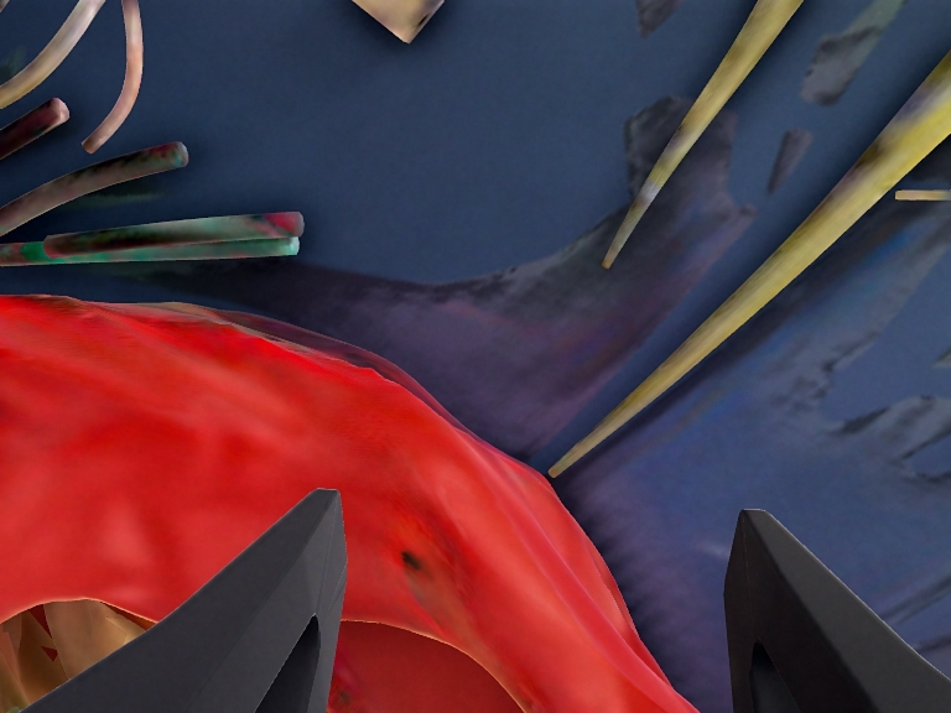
How far does the TCP still need to travel forward to reach the level of the thin green stick @ x=244, y=249?
Options: 26.9 centimetres | 13.4 centimetres
13.4 centimetres
Please find the distance between the dark thin rod @ x=31, y=125 and the gripper's fingertips.
Options: 21.1 centimetres | 36.0 centimetres
21.1 centimetres
gripper pushed 30 centimetres where it points... still short of the thin mottled stick @ x=195, y=228?
Options: Yes | No
No
